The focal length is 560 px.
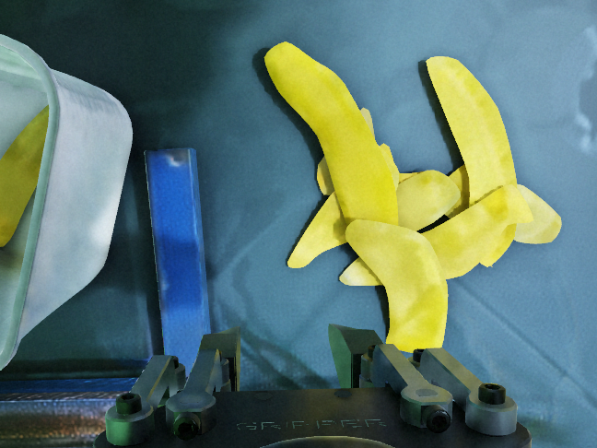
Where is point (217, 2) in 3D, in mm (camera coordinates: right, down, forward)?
(-46, -123, 321)

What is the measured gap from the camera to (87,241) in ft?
0.91

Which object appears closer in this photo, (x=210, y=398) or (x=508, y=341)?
(x=210, y=398)

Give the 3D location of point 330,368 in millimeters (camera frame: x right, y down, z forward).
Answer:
(20, 93, 353)

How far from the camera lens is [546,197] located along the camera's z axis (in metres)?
0.35

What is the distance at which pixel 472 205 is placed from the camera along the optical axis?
13.15 inches

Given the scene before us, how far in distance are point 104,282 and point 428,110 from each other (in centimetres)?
22.1

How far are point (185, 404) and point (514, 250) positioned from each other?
28.1 centimetres

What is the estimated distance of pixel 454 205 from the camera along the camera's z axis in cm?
33.9

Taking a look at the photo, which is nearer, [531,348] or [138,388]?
[138,388]

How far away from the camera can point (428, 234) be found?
334mm

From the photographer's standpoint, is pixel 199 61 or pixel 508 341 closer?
pixel 199 61

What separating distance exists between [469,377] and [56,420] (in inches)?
9.45

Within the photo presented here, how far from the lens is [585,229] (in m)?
0.35

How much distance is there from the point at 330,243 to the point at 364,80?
3.77 inches

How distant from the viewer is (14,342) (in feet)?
0.66

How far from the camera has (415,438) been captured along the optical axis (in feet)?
0.38
